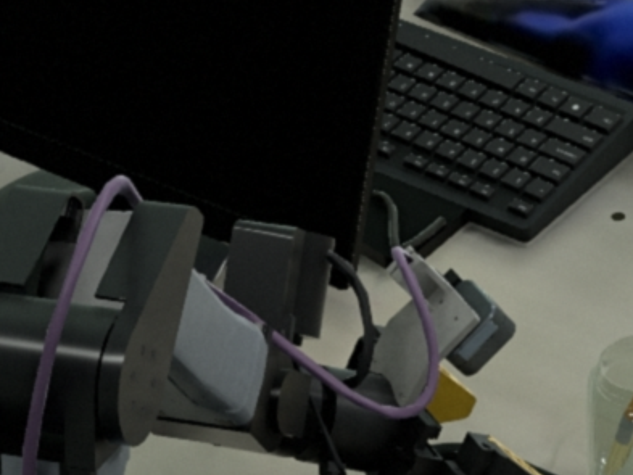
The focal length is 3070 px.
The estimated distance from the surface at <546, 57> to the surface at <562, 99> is 0.3 feet.
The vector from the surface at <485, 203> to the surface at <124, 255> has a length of 2.3 feet.
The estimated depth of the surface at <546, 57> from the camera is 7.4 feet.
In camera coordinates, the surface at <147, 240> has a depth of 4.7 feet.
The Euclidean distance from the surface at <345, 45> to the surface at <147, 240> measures 1.6 feet.
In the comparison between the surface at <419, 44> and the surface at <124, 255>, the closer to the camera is the surface at <124, 255>.
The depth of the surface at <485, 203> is 6.9 feet.
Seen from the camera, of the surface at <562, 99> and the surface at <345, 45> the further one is the surface at <562, 99>.
